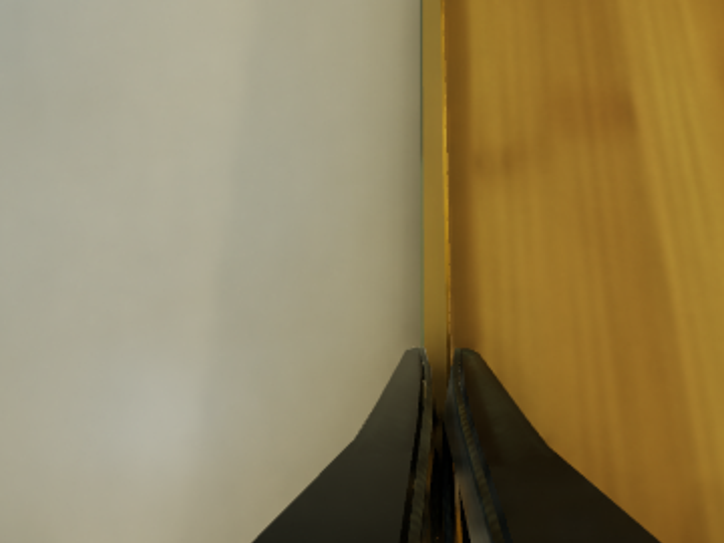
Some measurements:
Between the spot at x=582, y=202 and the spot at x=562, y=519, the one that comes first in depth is the spot at x=562, y=519.
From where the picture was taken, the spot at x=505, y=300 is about 0.12 m away.
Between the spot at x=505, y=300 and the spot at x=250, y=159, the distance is 0.07 m.
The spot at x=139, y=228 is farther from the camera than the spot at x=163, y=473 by 0.02 m.
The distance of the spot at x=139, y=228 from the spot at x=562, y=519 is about 0.11 m.
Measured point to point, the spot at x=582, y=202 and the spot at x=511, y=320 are 0.03 m apart.
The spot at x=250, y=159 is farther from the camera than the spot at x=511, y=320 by 0.03 m.
